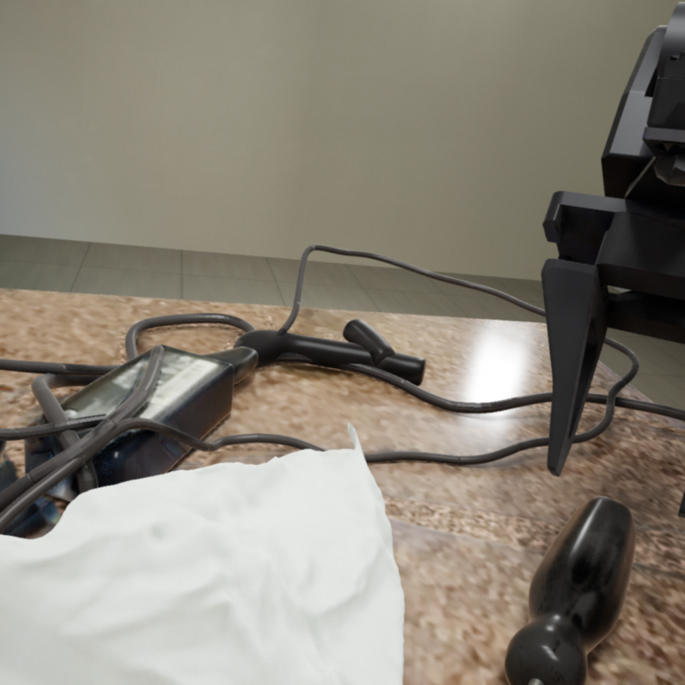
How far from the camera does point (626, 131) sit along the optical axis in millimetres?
270

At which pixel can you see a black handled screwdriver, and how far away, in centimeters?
(558, 615), 23.1 centimeters

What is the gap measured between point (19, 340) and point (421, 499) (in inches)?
10.30

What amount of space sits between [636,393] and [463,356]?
0.405 feet

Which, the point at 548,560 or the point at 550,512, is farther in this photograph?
the point at 550,512

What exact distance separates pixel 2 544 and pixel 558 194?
22.5 cm

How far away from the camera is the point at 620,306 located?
11.47 inches

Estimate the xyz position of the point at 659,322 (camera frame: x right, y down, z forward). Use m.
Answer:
(0.130, -0.008, 0.283)

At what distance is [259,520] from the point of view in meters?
0.22

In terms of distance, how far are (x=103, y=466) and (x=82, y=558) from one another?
0.269ft

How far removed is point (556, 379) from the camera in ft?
0.85

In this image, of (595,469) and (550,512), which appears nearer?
(550,512)

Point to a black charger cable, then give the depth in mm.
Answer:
(215, 446), 317 mm

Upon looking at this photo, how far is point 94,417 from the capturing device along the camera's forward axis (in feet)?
0.89

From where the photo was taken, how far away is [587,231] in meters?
0.28

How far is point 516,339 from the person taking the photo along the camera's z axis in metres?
0.56

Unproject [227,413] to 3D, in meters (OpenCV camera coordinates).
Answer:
(-0.061, 0.038, 0.366)

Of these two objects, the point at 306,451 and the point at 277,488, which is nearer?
the point at 277,488

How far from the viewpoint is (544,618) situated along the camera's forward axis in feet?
0.76
